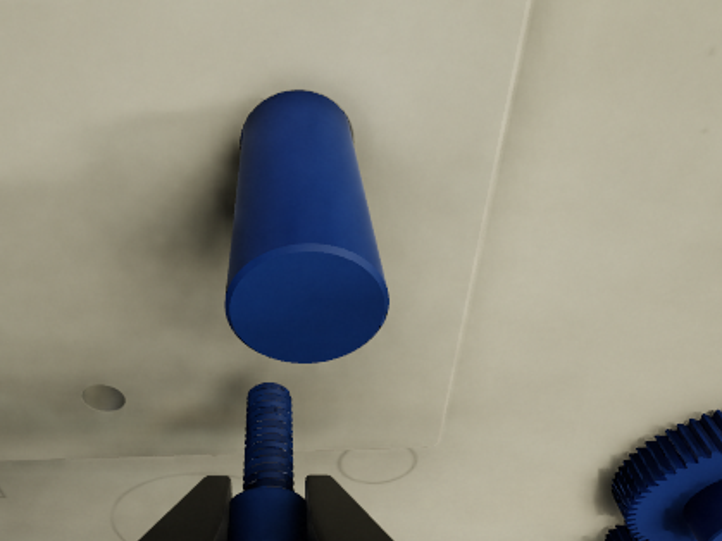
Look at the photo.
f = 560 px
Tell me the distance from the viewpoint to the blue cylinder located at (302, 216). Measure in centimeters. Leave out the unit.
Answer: 5.4
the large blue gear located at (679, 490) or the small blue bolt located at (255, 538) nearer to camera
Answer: small blue bolt
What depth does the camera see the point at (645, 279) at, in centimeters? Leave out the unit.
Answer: 12.9
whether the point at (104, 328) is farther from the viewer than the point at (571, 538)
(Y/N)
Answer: N
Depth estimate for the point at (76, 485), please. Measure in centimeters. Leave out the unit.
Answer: 15.9
